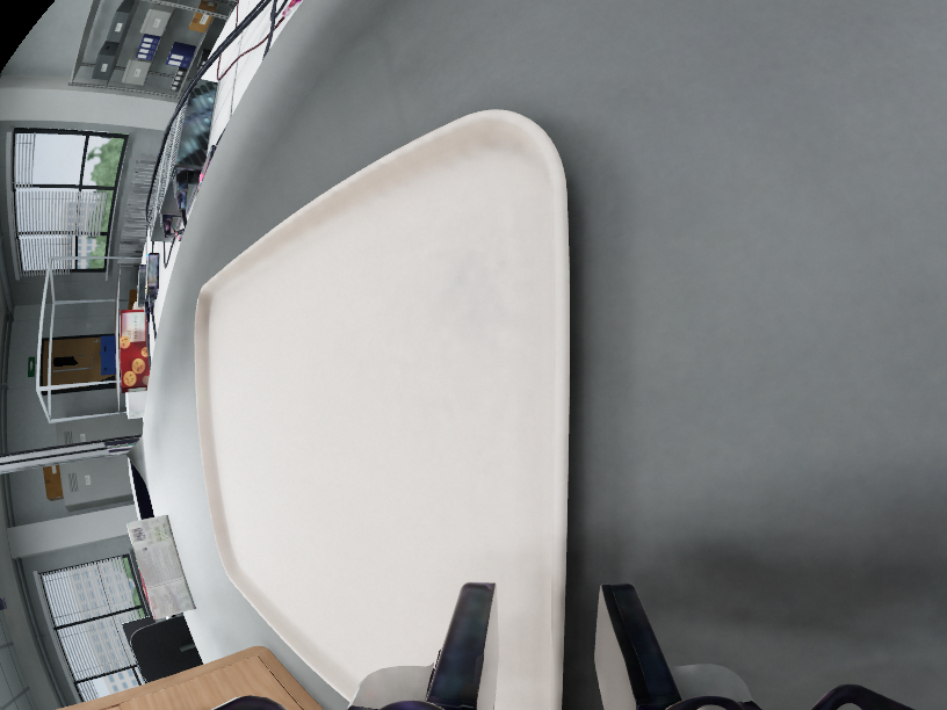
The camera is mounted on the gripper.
**Question:** Figure out the distance from the fingertips to the tray at [398, 487].
**Answer:** 92 mm

**Question:** How far are the fingers' ends from the spot at pixel [335, 595]?
**Answer:** 171 mm

**Question:** From the fingertips, how far forward (along the gripper axis) is the spot at pixel [370, 585]?
**Answer:** 90 mm

**Question:** What is the remaining forward travel for the fingers to reach the spot at pixel [530, 610]?
**Answer:** 39 mm

**Question:** In which direction and by how much should the end effector translate sideways to align with the spot at pixel [370, 585]?
**Answer:** left 78 mm

